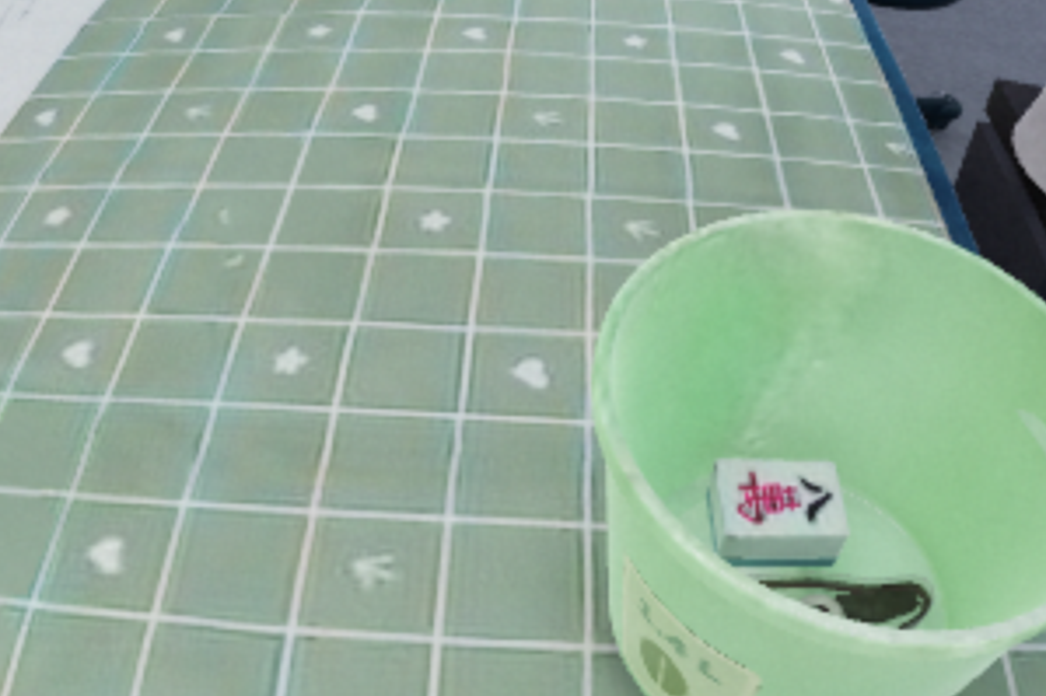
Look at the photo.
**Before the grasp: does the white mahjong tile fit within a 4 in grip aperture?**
yes

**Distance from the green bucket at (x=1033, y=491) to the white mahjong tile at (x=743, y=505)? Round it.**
~4 in

